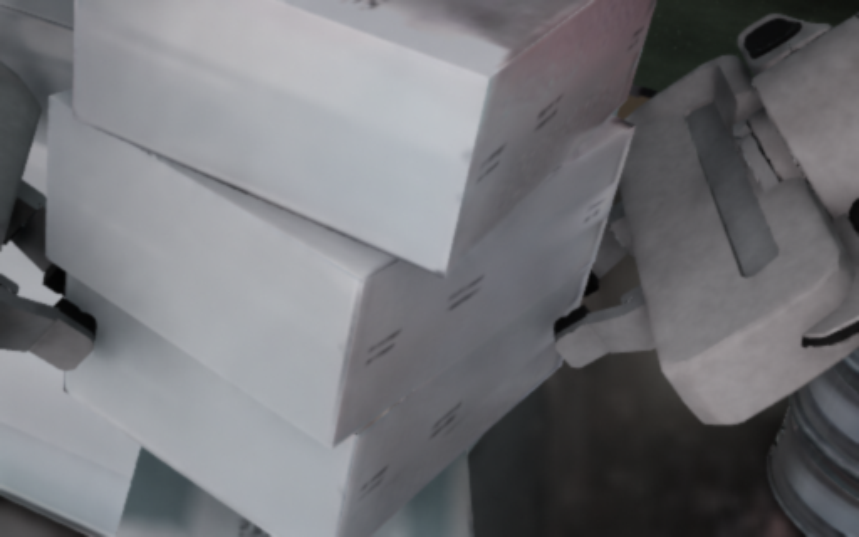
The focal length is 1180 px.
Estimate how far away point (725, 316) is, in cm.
41.5
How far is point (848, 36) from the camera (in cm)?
44.6
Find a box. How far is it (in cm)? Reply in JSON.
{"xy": [331, 329], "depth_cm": 34.9}
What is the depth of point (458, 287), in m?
0.39
